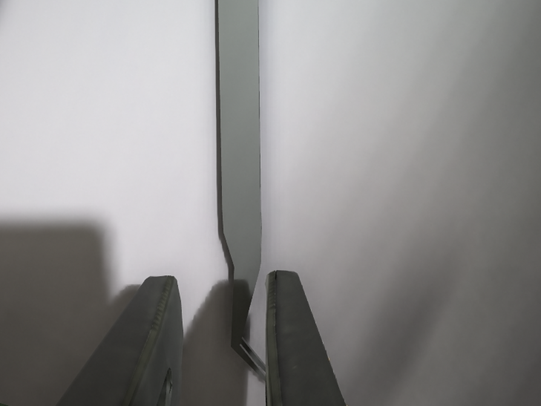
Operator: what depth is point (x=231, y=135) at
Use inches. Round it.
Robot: 5 in.
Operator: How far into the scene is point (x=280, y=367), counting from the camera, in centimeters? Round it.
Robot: 7 cm.
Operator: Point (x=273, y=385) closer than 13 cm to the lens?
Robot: Yes.
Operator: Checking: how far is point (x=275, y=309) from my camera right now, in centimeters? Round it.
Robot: 8 cm.
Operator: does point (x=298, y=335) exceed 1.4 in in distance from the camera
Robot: Yes.
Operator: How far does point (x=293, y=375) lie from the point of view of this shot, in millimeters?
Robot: 72 mm.
